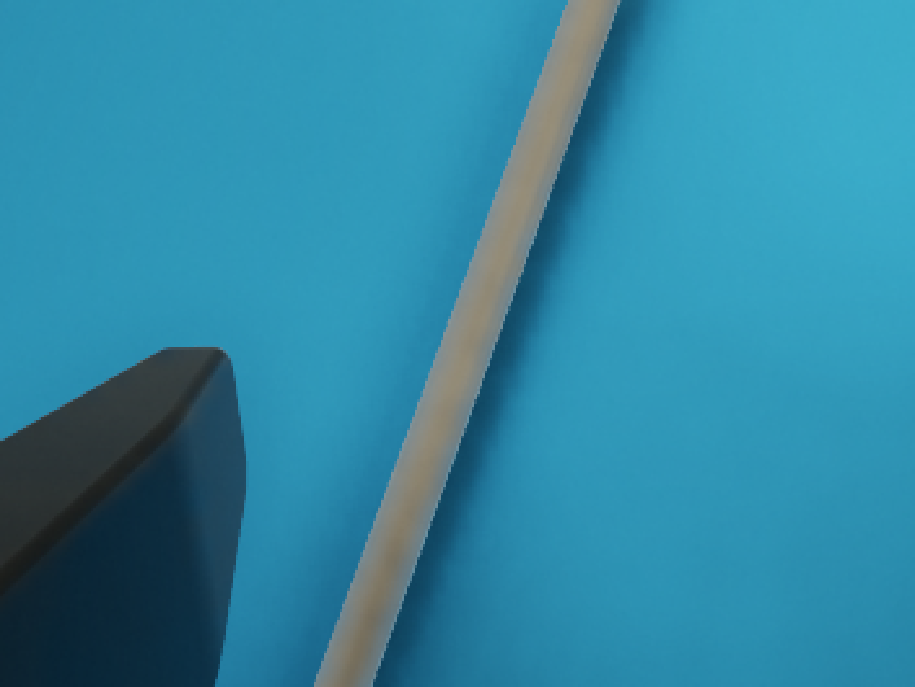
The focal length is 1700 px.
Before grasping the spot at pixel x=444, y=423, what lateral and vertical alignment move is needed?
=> Left: 2.5cm, down: 1.3cm
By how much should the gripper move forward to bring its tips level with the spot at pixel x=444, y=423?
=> 2.3cm
